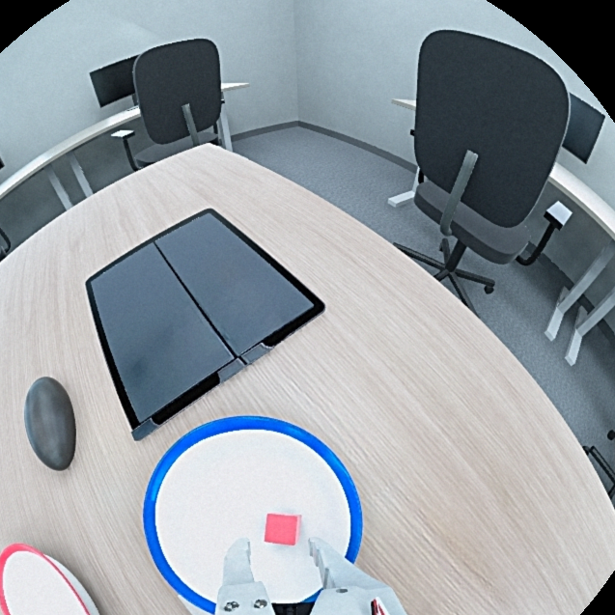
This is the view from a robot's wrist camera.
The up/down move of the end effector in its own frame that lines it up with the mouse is 5.3 cm up.
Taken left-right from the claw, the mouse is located 20.8 cm left.
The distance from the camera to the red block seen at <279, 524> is 15.3 cm.
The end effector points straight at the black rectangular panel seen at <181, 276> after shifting 11.2 cm left and 21.1 cm up.
